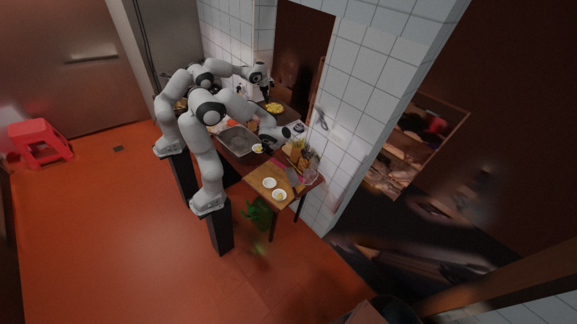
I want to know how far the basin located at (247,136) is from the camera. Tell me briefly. Somewhere near 1.69 m.
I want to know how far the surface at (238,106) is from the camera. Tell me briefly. Somewhere near 0.91 m.
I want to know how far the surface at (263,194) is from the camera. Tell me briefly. Somewhere near 1.38 m.
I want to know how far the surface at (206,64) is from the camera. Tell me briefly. Somewhere near 1.31 m.
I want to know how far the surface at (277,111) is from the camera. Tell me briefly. Somewhere near 1.82 m.
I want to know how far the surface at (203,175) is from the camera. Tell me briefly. Somewhere near 1.02 m.
